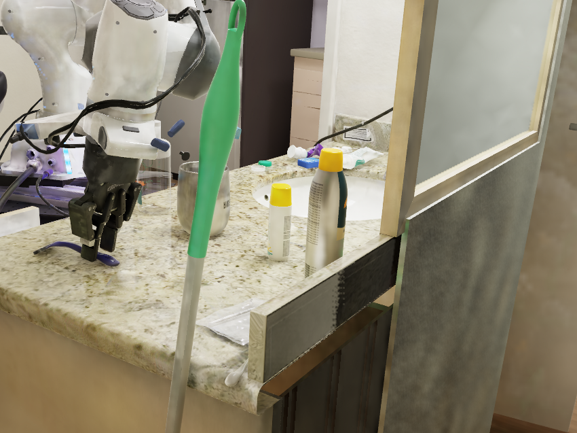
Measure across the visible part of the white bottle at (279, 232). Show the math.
Actual size: about 8.6 cm
Endpoints: (278, 260), (280, 206)
Size in pixels = sqrt((280 - 278)^2 + (260 - 206)^2) = 54 px
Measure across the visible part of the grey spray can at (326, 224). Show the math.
Actual size: about 5.2 cm
Endpoints: (307, 223), (345, 226)
Size in pixels = sqrt((345 - 307)^2 + (226 - 223)^2) = 38 px
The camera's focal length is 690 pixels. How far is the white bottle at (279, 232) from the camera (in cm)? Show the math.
Distance = focal length * actual size / size in pixels = 690 * 8.6 / 54 = 109.9 cm
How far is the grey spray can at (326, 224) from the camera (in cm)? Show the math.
Distance = focal length * actual size / size in pixels = 690 * 5.2 / 38 = 94.4 cm
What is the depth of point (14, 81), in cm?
252.9
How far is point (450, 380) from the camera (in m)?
1.410
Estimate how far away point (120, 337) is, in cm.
80.4
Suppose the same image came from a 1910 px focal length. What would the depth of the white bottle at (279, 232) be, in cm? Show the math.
Distance = focal length * actual size / size in pixels = 1910 * 8.6 / 54 = 304.2 cm
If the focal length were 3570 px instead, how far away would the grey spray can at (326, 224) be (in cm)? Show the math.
Distance = focal length * actual size / size in pixels = 3570 * 5.2 / 38 = 488.5 cm
